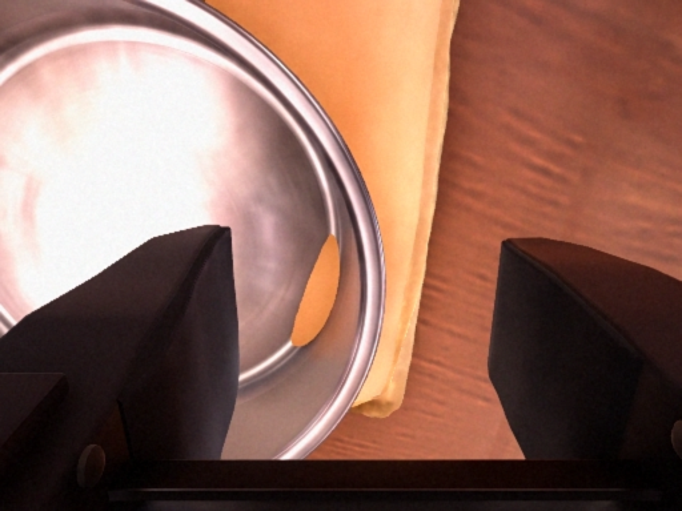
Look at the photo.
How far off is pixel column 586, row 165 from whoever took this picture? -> 111 millimeters.
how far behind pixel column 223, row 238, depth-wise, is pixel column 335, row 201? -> 37 millimeters.
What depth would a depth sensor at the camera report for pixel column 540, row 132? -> 108 millimeters.
